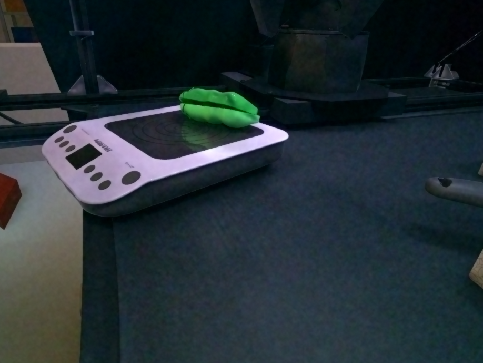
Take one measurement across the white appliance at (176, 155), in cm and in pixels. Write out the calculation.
Physical size ≈ 18.4 cm
Endpoints: (56, 175), (288, 137)
Apparent size = √((288 − 56)² + (175 − 137)²) = 235 px
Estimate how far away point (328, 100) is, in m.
0.36
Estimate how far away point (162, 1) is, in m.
0.47
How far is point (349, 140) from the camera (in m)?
0.36
